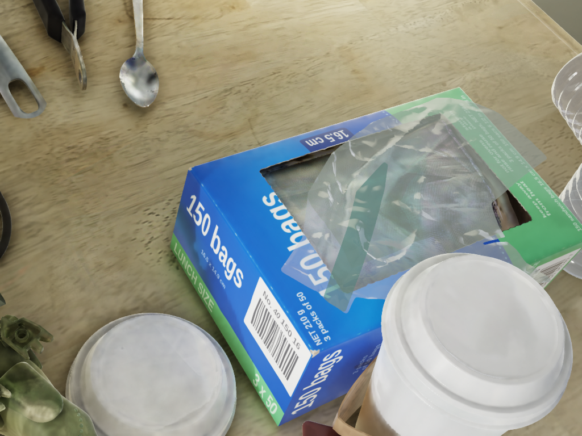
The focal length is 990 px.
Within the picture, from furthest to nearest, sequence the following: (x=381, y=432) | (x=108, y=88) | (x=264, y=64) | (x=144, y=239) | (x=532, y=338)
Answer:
(x=264, y=64) → (x=108, y=88) → (x=144, y=239) → (x=381, y=432) → (x=532, y=338)

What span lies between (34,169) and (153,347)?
0.155 m

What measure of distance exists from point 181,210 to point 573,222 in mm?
227

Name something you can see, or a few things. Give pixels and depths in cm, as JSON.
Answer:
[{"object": "metal spoon", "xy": [137, 79], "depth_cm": 67.6}, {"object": "blue box", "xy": [325, 338], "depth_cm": 48.8}]

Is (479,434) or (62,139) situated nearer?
(479,434)

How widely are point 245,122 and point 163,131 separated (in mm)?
58

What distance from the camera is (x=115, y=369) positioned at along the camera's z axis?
1.688 ft

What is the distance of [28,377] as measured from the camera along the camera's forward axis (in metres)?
0.472

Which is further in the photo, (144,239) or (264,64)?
(264,64)

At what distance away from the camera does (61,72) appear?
2.186 ft

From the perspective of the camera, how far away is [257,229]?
20.36 inches

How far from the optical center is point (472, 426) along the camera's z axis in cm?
43.7

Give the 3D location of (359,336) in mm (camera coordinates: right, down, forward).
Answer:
(34, 60, 497)

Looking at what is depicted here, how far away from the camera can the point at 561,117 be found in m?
0.754

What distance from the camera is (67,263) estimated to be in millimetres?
575

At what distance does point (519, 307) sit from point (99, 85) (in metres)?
0.339

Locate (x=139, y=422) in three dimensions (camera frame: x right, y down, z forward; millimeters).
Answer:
(-76, 103, 499)

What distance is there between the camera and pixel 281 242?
0.514m
